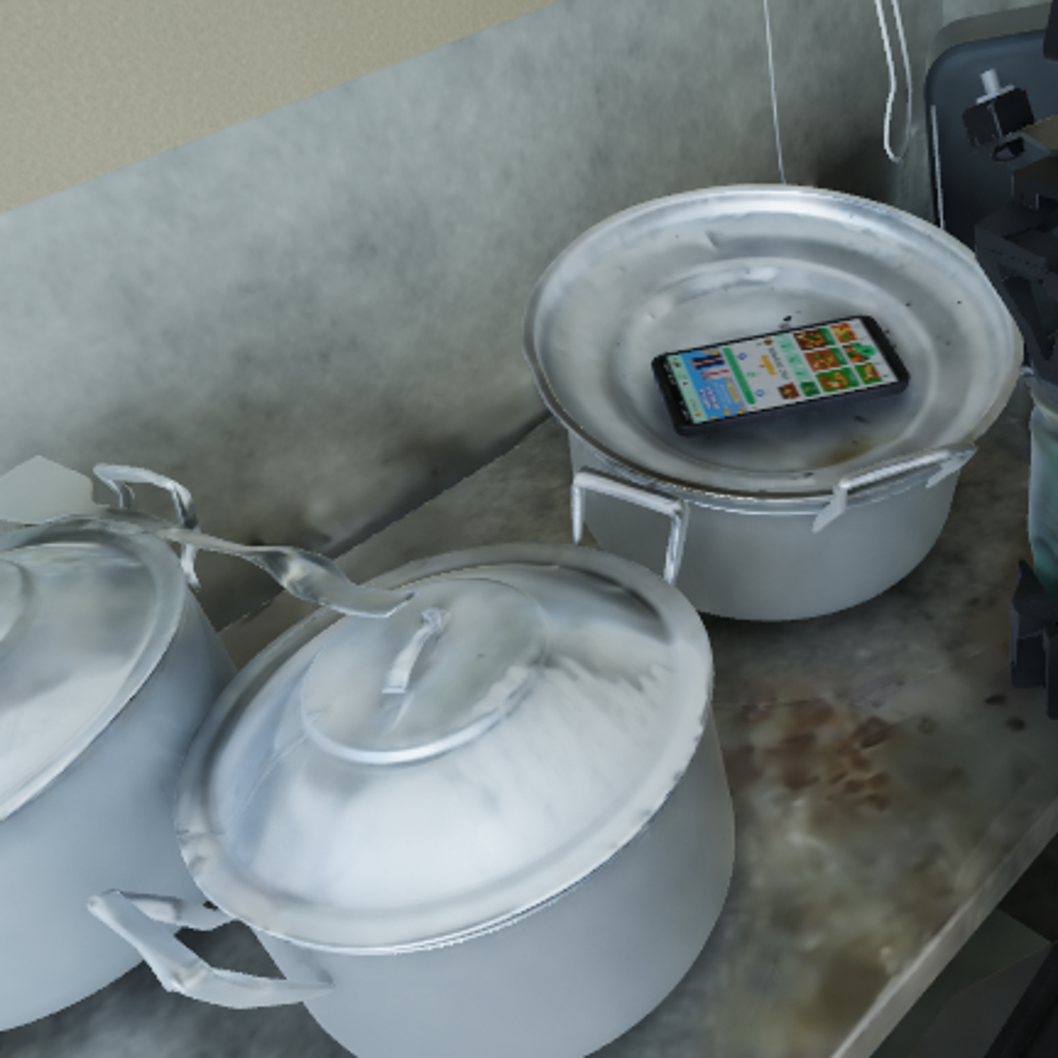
- Which is nearer in depth, the black smartphone or the silver domed cookware at <454, 765>?
- the silver domed cookware
- Given the domed lid at <60, 628> and the steel spatula, return the one farther from the camera.
- the steel spatula
